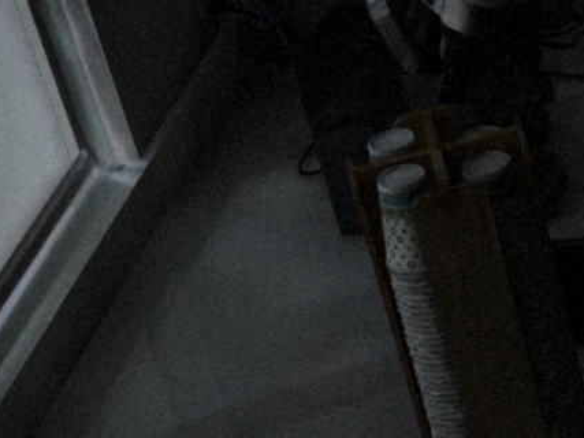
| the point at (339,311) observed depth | 3.22 meters |
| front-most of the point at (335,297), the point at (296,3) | the point at (335,297) |
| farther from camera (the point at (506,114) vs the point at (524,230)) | the point at (506,114) |
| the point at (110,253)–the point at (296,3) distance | 0.89 meters |
